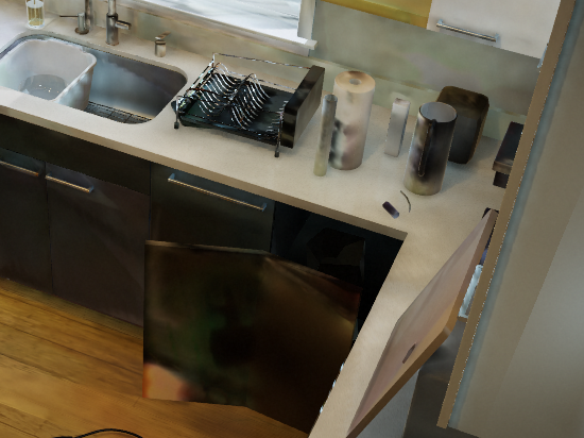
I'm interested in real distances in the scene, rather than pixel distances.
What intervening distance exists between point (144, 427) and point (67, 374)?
376 millimetres

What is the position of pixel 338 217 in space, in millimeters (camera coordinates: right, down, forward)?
(141, -5, 3230)

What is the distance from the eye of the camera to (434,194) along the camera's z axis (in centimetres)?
332.2

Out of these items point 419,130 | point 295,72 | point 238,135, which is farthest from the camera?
point 295,72

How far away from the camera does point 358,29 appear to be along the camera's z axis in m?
3.576

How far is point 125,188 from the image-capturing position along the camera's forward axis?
3511mm

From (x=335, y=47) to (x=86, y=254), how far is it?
114.8 cm

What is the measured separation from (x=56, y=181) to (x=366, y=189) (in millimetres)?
1065

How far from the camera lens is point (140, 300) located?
12.481ft

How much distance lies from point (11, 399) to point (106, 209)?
760 millimetres

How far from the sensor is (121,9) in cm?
385.5

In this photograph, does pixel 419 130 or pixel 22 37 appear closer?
pixel 419 130

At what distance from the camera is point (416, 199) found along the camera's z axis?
3299 millimetres

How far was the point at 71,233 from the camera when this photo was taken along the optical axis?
12.251 feet

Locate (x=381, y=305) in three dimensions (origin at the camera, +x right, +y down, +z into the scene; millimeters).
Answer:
(247, 238, 2907)

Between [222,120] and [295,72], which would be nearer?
[222,120]

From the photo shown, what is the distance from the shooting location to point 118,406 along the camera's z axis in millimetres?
3703
